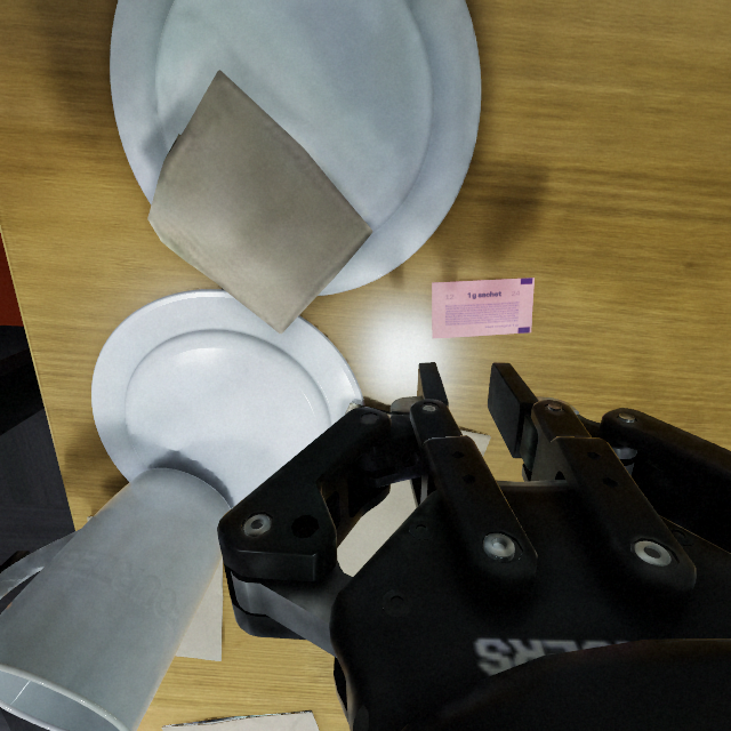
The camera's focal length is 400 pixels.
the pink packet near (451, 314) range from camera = 25 centimetres
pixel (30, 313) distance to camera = 25 centimetres
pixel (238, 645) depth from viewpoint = 37 centimetres
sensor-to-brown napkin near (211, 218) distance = 22 centimetres
